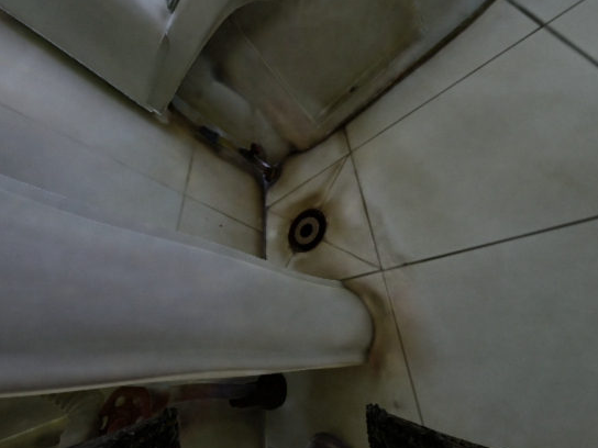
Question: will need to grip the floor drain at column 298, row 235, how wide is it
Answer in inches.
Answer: About 4.7 inches across.

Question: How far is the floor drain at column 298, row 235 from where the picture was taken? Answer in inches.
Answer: The camera is 21.4 inches from the floor drain at column 298, row 235.

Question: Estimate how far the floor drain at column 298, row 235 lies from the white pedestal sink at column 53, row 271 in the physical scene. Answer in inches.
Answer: Somewhere around 18.7 inches.

